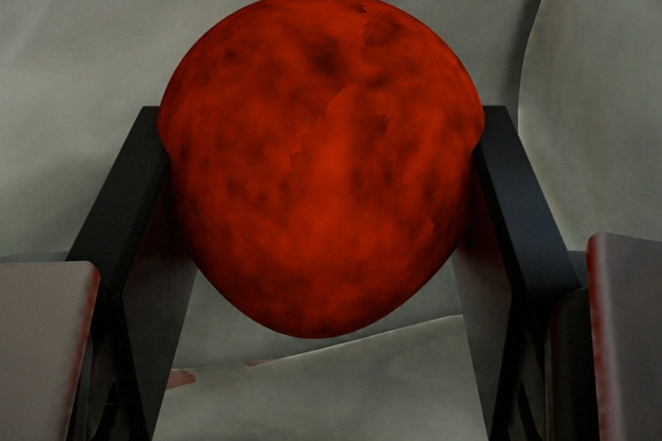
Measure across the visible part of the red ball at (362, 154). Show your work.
True span ~ 3.7 cm
Opposite edges: (171, 192), (482, 131)
Span in the image = sqrt((482 - 171)**2 + (192 - 131)**2) = 317 px
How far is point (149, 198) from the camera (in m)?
0.08
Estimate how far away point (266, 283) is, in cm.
7.4
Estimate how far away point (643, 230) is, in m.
0.14
